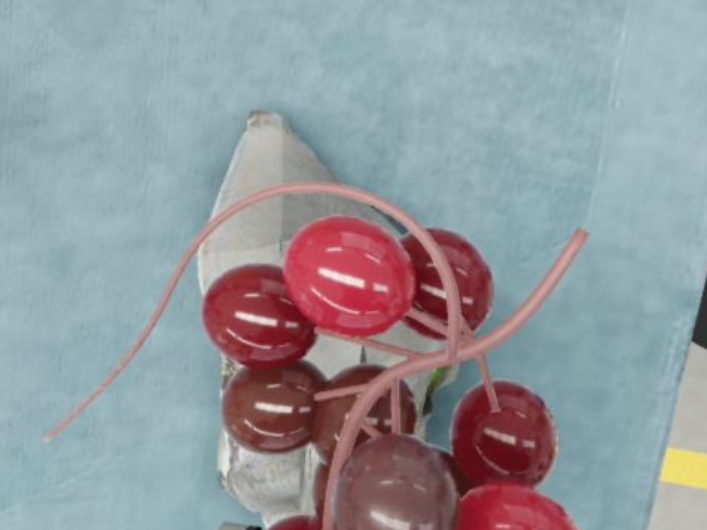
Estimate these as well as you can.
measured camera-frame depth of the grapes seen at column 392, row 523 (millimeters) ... 123
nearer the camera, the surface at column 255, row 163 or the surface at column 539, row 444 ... surface at column 539, row 444
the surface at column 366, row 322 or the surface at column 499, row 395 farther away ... surface at column 499, row 395
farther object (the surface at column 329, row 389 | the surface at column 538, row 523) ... surface at column 329, row 389
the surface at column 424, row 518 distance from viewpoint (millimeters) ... 124
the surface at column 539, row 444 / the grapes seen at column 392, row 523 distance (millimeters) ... 43
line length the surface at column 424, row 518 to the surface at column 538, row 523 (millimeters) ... 21
